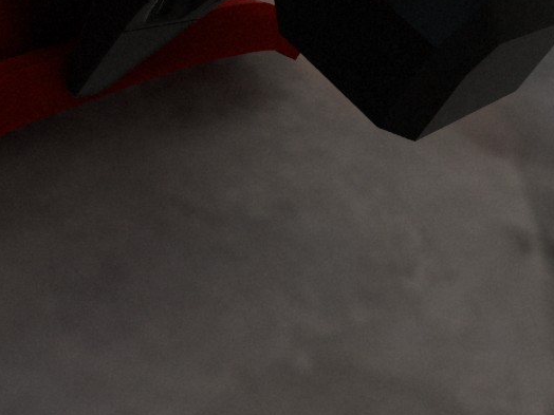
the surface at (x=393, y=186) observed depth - 27.0cm
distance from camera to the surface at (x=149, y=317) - 22.1cm
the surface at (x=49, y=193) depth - 24.6cm
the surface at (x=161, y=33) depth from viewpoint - 21.8cm
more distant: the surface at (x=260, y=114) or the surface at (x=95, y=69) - The surface at (x=260, y=114)
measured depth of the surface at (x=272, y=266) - 23.9cm
